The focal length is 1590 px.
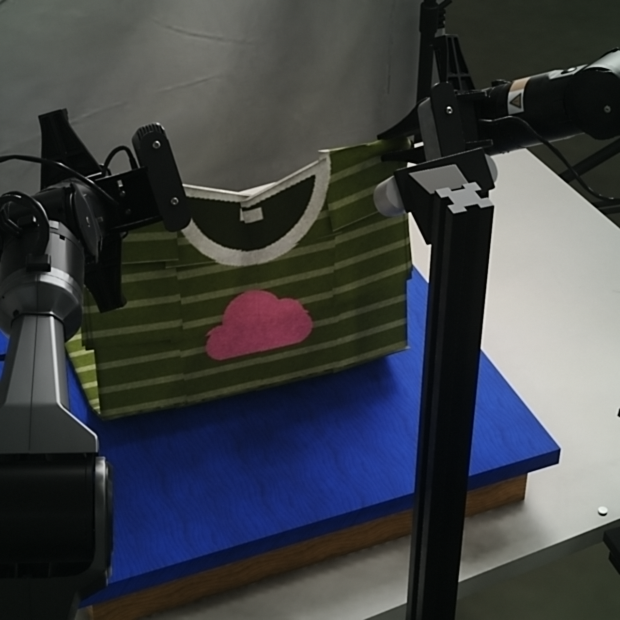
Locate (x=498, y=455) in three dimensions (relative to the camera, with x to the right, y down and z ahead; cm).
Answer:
(17.7, 13.6, 149.1)

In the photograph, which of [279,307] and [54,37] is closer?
[279,307]

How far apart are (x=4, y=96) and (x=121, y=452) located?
89.4cm

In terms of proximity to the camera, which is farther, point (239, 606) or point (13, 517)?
point (239, 606)

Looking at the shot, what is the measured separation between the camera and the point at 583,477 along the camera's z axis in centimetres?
158.1

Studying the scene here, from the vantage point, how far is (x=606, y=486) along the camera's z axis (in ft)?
5.157

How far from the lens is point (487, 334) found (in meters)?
1.760

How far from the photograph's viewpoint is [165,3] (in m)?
2.274

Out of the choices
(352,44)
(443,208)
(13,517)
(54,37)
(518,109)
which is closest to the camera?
(13,517)

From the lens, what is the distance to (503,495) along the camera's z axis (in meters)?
1.537

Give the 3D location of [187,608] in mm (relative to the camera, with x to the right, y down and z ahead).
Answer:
(-111, 271, 1441)

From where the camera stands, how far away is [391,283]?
4.973 ft

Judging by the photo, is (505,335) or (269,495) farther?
(505,335)

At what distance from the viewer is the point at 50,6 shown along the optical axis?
219.0 cm

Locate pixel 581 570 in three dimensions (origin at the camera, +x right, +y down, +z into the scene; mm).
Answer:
(427, 410, 2494)

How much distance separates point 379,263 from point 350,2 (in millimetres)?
1107

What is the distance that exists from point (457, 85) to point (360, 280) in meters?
0.219

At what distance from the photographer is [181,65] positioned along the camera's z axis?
234.0cm

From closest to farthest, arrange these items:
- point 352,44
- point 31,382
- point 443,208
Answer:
point 31,382
point 443,208
point 352,44

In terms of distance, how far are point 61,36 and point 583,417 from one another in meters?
0.987

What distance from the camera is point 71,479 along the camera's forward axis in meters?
0.919

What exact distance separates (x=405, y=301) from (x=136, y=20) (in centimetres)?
90.9

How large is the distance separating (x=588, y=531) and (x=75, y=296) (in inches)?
26.68
